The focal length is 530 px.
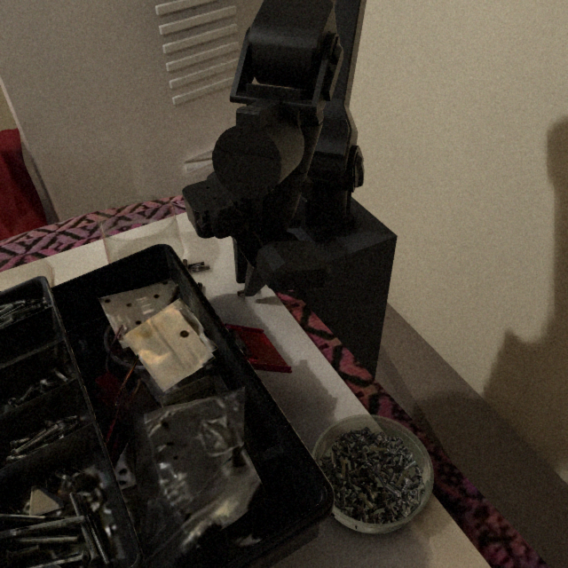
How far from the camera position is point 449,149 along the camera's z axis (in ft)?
3.689

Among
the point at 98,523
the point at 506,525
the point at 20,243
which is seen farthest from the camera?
the point at 20,243

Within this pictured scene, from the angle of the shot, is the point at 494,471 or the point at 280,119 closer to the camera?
the point at 280,119

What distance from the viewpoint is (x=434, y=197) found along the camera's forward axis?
4.006 feet

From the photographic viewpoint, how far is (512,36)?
899 millimetres

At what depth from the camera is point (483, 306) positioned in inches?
47.16

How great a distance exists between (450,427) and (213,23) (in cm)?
118.2

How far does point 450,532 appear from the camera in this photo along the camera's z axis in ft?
1.308

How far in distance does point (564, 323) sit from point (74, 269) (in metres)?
0.874

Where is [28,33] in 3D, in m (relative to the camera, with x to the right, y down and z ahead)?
(-0.539, -0.530, 1.116)

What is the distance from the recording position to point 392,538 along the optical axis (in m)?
0.396

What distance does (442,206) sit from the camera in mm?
1207

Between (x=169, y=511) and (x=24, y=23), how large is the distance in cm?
112.5

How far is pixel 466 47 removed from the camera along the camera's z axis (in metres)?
0.994

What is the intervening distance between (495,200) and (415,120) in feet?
0.890

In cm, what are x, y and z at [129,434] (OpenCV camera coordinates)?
(-12.7, 12.4, 43.4)

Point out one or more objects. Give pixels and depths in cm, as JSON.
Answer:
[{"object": "mixed screws", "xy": [334, 461], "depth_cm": 42.9}]

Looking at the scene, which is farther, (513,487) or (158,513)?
(513,487)
